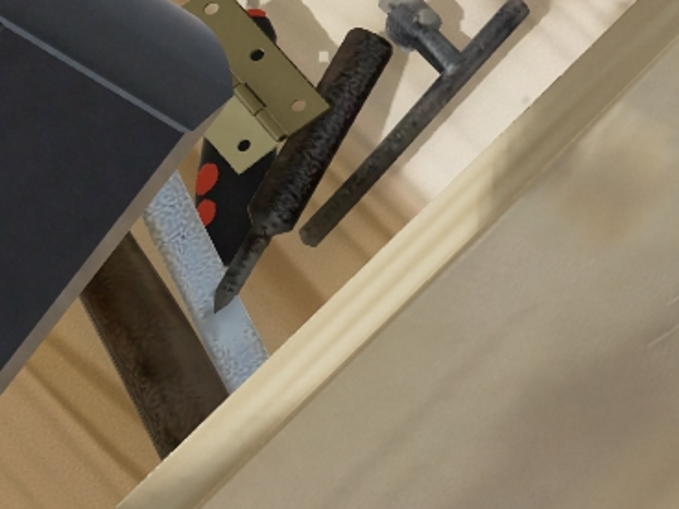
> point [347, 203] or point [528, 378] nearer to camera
Point [528, 378].
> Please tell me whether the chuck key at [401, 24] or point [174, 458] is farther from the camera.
The chuck key at [401, 24].
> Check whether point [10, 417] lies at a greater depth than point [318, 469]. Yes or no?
Yes.
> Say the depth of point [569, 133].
1.58 m.
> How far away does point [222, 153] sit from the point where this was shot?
1.95 m.
